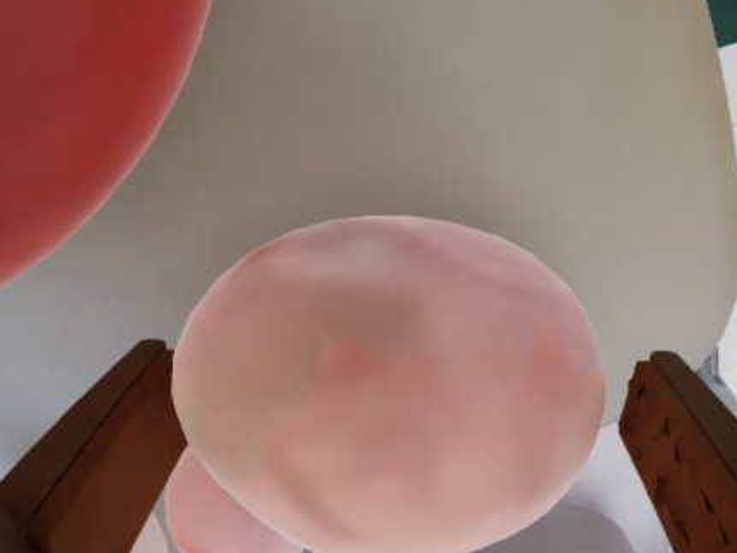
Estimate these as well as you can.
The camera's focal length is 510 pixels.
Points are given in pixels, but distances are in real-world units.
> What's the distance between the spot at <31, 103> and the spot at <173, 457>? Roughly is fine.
Roughly 2 in.
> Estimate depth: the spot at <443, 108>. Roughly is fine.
Roughly 3 in.
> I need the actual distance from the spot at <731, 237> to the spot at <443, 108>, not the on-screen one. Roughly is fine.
Roughly 2 in.
